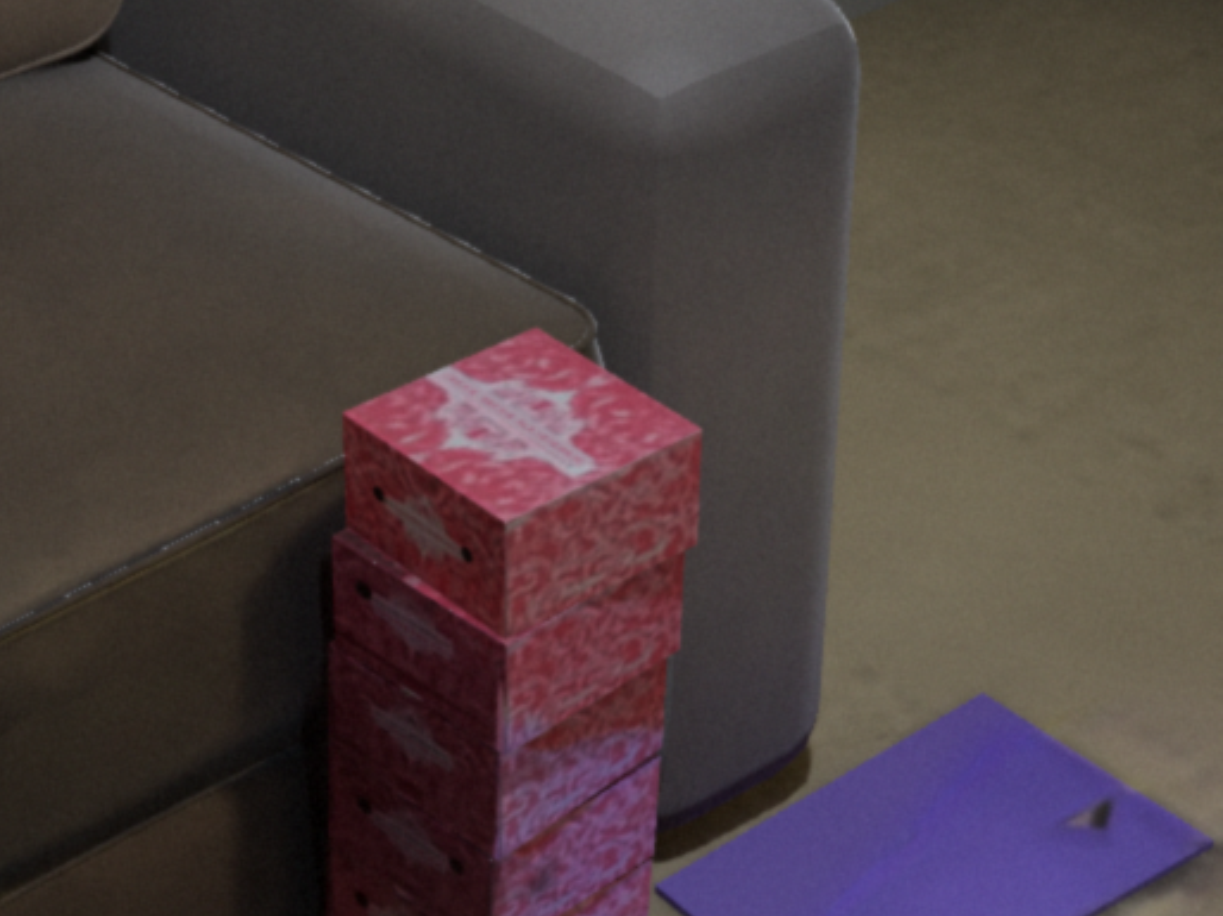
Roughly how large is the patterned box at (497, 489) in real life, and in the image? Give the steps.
Physical size: about 17.8 cm
Endpoints: (378, 548), (666, 406)
Apparent size = sqrt((666 - 378)^2 + (548 - 406)^2) = 321 px
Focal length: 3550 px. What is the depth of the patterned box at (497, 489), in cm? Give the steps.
Distance from the camera = focal length * physical size / apparent size = 3550 * 17.8 / 321 = 196.9 cm
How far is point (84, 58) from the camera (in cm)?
249.8
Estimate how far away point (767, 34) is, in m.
2.166
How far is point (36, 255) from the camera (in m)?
2.221
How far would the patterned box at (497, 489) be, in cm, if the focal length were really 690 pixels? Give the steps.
Distance from the camera = focal length * physical size / apparent size = 690 * 17.8 / 321 = 38.3 cm
